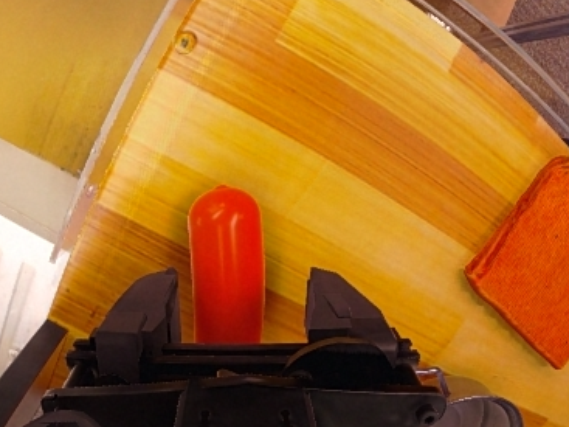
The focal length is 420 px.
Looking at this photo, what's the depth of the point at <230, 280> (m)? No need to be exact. approx. 0.14 m
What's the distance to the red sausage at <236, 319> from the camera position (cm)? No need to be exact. approx. 15 cm
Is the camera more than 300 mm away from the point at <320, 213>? nope
